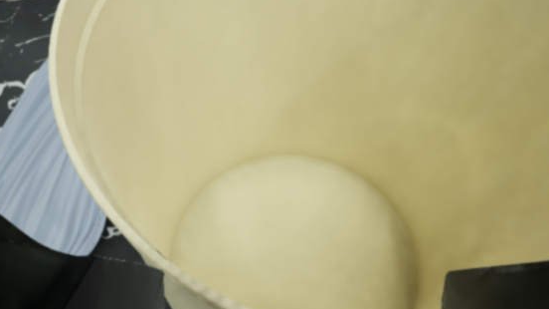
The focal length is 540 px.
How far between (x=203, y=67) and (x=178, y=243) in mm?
150

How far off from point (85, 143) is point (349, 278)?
0.276 meters

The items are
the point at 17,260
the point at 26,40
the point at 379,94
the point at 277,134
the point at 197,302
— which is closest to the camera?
the point at 17,260

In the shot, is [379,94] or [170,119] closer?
[170,119]

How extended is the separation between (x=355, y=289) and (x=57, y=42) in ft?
0.972

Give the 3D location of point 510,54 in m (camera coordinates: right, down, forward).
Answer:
(0.126, -0.054, 0.292)

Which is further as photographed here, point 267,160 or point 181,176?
point 267,160

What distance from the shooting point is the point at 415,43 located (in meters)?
0.337

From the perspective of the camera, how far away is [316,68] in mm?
377

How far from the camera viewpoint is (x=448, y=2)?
1.005ft

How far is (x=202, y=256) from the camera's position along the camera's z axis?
16.24 inches

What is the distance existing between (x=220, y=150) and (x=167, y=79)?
116mm

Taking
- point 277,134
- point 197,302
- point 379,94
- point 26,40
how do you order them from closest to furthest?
point 197,302 → point 379,94 → point 277,134 → point 26,40

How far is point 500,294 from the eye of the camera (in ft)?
0.297

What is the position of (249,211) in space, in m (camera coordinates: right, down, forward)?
(-0.021, 0.046, 0.436)

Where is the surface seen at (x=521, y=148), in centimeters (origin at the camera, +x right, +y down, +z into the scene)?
(13.4, -0.3, 29.6)

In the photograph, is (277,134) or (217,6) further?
(277,134)

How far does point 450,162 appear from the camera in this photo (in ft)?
1.190

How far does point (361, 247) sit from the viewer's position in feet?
1.403

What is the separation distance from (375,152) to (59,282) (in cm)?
37.8

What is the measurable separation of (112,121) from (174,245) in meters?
0.183

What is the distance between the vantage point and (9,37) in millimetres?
513

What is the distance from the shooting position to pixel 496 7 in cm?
28.8
